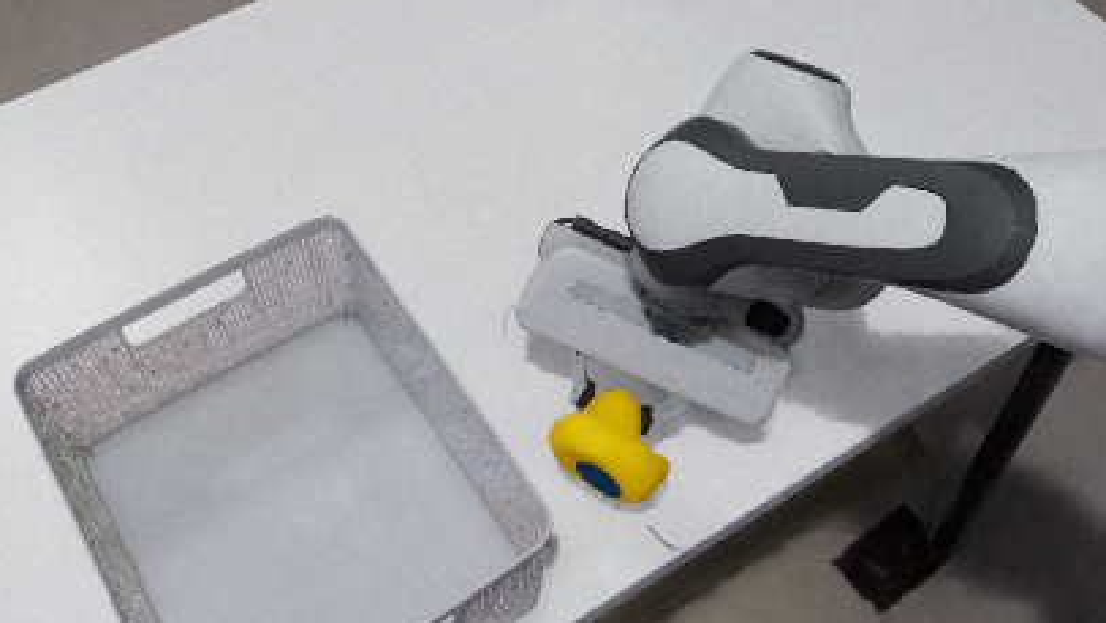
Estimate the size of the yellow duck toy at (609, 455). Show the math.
True size ≈ 7.8 cm
Edge pixels: (584, 408), (635, 503)
Size in the image = √((635 − 584)² + (503 − 408)²) = 108 px
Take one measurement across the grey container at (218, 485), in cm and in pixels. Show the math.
True size ≈ 28.6 cm
Edge pixels: (103, 595), (474, 400)
Size in the image = √((474 − 103)² + (595 − 400)²) = 419 px
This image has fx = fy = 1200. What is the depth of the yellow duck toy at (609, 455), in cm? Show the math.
Depth = focal length × true size ÷ size in the image = 1200 × 7.8 ÷ 108 = 86.7 cm
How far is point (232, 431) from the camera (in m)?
0.992
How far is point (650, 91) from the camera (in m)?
1.216
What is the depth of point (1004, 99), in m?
1.191
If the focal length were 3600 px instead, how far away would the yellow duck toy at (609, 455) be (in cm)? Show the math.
Depth = focal length × true size ÷ size in the image = 3600 × 7.8 ÷ 108 = 260.0 cm
